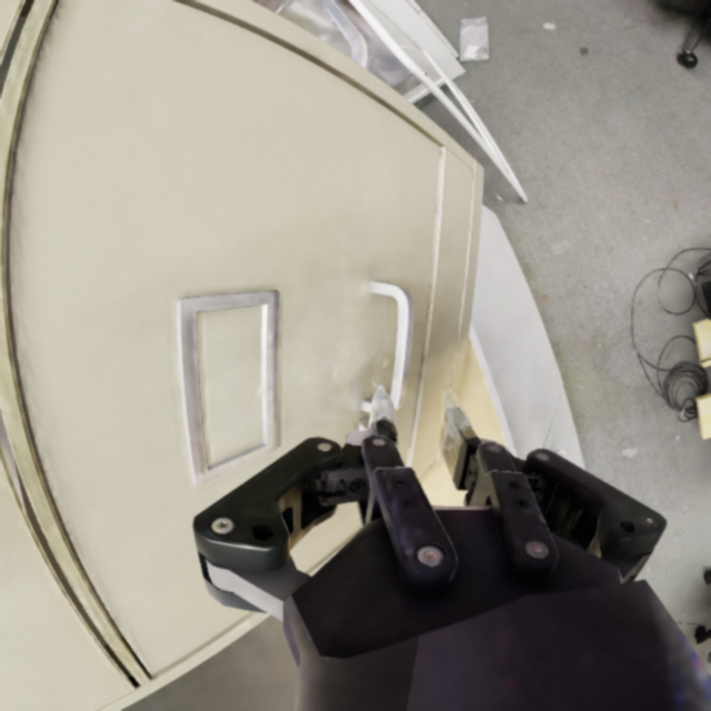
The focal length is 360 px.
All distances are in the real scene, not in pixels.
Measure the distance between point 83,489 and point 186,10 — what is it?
200 millimetres

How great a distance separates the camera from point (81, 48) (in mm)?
67

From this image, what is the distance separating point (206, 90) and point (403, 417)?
29.7 centimetres

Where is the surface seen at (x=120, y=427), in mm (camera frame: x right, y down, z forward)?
(-93, 28, 122)

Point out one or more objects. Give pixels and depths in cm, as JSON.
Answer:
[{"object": "clear bag", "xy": [479, 39], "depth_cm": 103.6}]

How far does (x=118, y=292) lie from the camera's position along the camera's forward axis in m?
0.11

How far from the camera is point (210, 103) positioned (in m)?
0.12

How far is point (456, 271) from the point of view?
0.36m

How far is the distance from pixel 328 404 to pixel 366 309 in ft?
0.23

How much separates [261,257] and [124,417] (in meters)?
0.09

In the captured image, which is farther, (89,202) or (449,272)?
(449,272)

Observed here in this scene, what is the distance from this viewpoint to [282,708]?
0.37m

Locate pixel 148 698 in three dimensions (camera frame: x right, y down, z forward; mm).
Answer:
(-406, 672, 401)

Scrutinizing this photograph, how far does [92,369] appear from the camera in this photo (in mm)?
109

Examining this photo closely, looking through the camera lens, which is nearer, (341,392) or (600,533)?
(600,533)

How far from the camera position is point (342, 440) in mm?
257

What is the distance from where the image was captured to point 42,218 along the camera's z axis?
0.08 metres

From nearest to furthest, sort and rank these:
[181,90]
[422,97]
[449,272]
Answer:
[181,90]
[449,272]
[422,97]
